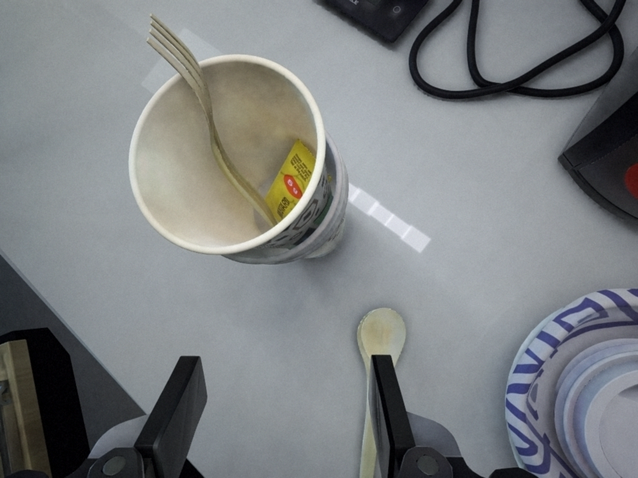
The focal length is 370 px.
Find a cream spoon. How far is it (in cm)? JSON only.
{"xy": [387, 338], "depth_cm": 29.8}
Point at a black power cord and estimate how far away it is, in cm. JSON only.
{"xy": [603, 18], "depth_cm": 29.7}
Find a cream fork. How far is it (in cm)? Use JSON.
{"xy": [232, 176], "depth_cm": 19.4}
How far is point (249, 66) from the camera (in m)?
0.164
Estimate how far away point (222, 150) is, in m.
0.191
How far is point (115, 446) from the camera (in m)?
0.100
